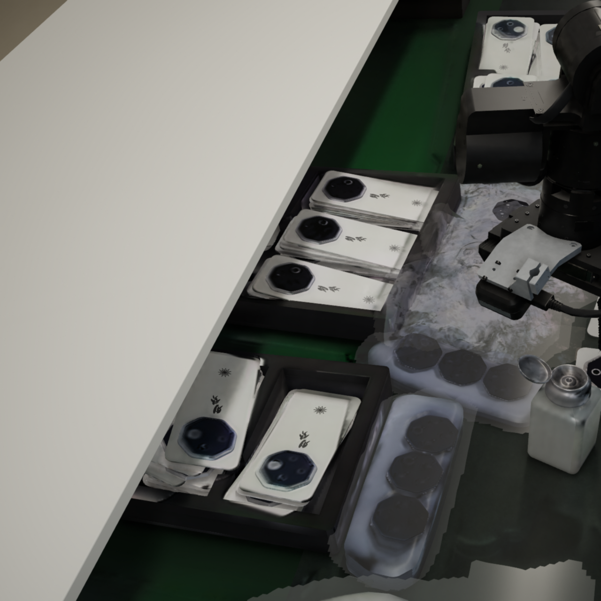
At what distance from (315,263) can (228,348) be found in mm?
158

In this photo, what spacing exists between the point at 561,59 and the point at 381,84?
918mm

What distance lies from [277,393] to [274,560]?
19.3 cm

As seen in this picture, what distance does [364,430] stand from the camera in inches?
37.88

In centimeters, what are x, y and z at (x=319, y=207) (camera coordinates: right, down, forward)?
(2.6, -12.4, 129.2)

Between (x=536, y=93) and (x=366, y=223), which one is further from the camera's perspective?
(x=366, y=223)

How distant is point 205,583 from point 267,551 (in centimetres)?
6.6

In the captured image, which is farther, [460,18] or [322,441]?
[460,18]

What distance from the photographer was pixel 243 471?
959 millimetres

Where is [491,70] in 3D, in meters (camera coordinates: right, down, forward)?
(0.294, -0.355, 1.485)

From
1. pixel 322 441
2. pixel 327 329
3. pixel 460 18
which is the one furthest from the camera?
pixel 460 18

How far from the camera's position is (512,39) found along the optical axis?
1555 mm

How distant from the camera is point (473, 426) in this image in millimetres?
1002

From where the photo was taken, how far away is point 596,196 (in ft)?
2.515

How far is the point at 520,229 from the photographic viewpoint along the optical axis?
0.799 metres

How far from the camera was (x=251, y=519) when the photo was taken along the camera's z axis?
0.904m

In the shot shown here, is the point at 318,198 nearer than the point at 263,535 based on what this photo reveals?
No

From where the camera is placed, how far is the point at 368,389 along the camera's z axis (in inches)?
39.56

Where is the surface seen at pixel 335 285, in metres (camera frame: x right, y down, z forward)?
(0.043, -0.018, 1.158)

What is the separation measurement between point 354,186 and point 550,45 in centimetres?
47.5

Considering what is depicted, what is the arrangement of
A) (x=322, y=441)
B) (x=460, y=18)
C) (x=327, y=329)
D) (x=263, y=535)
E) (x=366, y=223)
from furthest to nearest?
(x=460, y=18) → (x=366, y=223) → (x=327, y=329) → (x=322, y=441) → (x=263, y=535)

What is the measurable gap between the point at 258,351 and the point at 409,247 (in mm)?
233

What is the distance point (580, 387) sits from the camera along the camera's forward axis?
2.915ft
